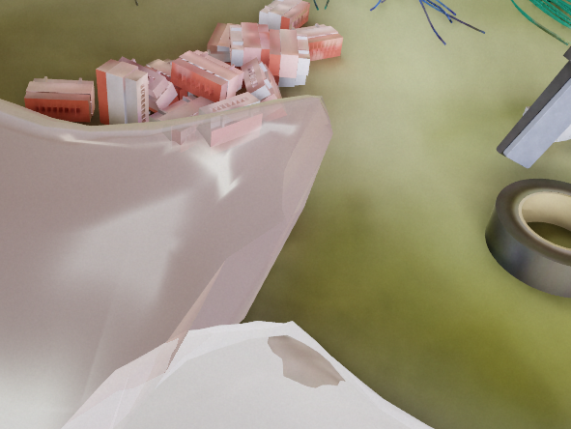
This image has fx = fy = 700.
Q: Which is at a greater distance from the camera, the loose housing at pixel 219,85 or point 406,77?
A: point 406,77
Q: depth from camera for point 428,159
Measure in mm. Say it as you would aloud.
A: three hundred fifty-three millimetres
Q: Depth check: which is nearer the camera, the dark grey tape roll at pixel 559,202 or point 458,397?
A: point 458,397
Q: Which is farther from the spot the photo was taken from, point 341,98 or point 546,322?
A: point 341,98
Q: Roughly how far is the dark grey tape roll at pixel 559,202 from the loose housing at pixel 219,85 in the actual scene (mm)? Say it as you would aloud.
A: one hundred sixty-seven millimetres
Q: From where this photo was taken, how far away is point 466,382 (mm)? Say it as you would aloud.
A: two hundred forty-eight millimetres
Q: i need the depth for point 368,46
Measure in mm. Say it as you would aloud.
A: four hundred forty-four millimetres
